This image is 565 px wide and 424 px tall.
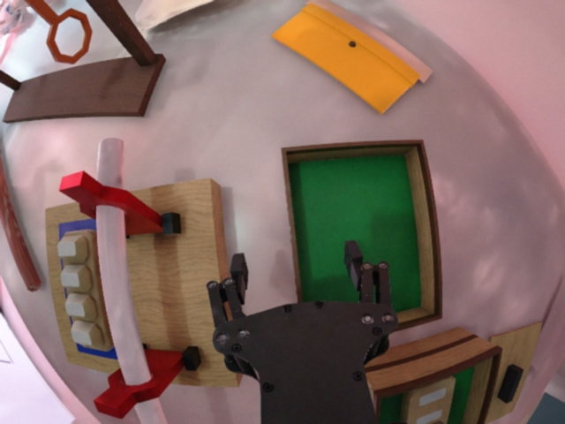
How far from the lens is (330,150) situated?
217 mm

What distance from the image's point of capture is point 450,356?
0.174m

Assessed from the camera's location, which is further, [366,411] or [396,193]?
[396,193]

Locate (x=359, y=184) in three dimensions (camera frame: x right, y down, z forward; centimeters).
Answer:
(7.7, -2.8, 24.3)

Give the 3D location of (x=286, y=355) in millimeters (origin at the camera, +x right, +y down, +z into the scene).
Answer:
(2, 62, 98)

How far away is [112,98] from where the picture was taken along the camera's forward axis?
0.820 feet

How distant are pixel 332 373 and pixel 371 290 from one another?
0.180 ft

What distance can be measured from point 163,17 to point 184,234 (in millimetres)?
309

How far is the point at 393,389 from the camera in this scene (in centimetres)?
15.4

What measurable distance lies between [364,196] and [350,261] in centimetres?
10.3

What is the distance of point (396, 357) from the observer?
204 mm

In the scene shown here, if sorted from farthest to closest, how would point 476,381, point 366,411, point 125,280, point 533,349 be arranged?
point 533,349, point 476,381, point 125,280, point 366,411

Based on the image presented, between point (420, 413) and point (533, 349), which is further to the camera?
point (533, 349)

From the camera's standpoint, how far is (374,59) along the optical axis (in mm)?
258

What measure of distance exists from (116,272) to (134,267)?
0.072 m

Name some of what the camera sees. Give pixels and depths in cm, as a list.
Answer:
- pale rod (112, 292): 14.1 cm
- rack (95, 93): 25.2 cm
- reddish-brown rod (20, 252): 22.6 cm
- tray (411, 348): 21.4 cm
- flat yellow rectangle (369, 78): 25.5 cm

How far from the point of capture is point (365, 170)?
244mm

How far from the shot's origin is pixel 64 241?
0.186 meters
